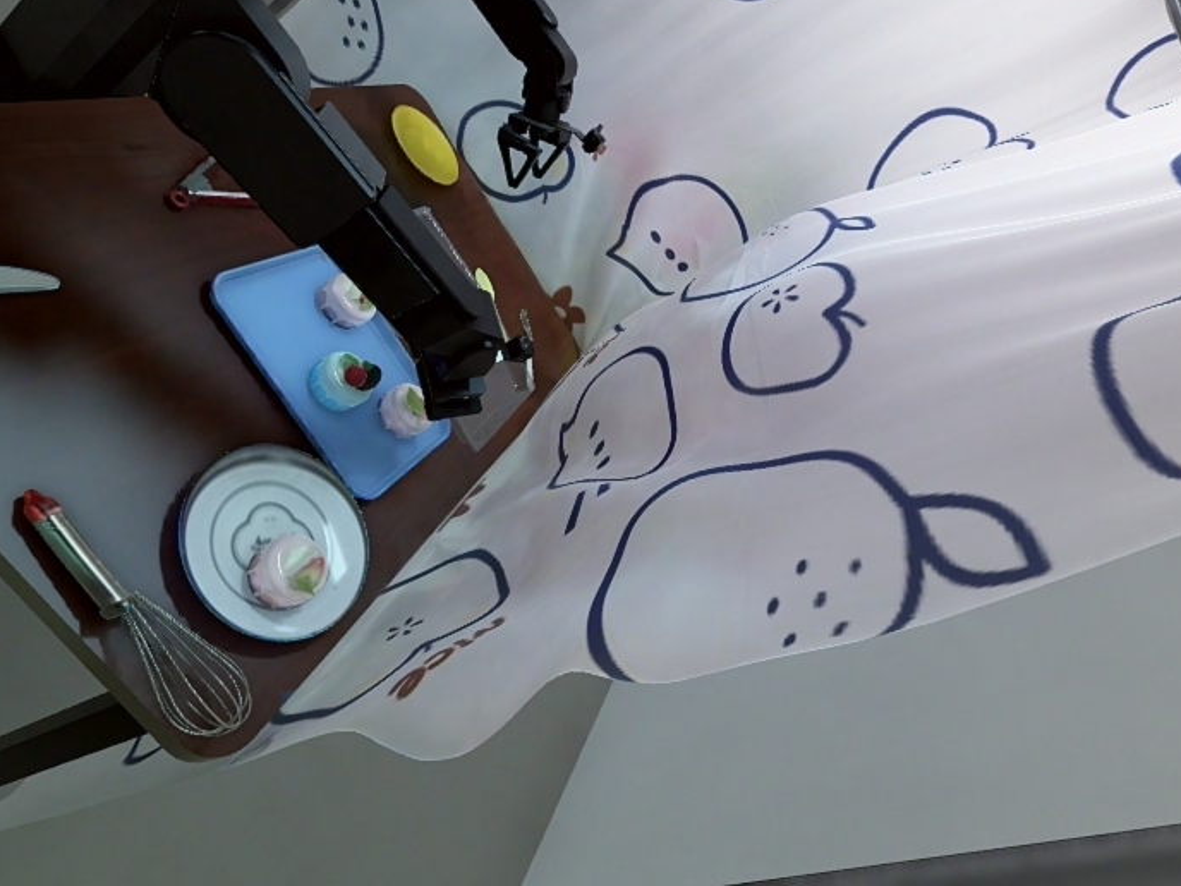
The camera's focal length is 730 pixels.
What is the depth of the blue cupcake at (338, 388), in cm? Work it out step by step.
Real span ≈ 7.0 cm
Edges: (329, 408), (355, 355)
Span in pixels = √((355 - 329)² + (408 - 355)²) = 59 px
Depth = focal length × real span / span in pixels = 730 × 7.0 / 59 = 86.6 cm
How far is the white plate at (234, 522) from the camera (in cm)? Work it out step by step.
Real span ≈ 20.1 cm
Edges: (202, 471), (344, 613)
Span in pixels = √((344 - 202)² + (613 - 471)²) = 201 px
Depth = focal length × real span / span in pixels = 730 × 20.1 / 201 = 73.0 cm
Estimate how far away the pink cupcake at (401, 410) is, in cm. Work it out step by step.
Real span ≈ 6.9 cm
Edges: (395, 386), (409, 437)
Span in pixels = √((409 - 395)² + (437 - 386)²) = 53 px
Depth = focal length × real span / span in pixels = 730 × 6.9 / 53 = 95.0 cm
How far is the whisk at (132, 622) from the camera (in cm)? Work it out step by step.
Real span ≈ 23.6 cm
Edges: (26, 516), (236, 726)
Span in pixels = √((236 - 26)² + (726 - 516)²) = 297 px
Depth = focal length × real span / span in pixels = 730 × 23.6 / 297 = 58.0 cm
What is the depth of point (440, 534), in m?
0.96
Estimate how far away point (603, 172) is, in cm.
131.8
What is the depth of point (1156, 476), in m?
0.39
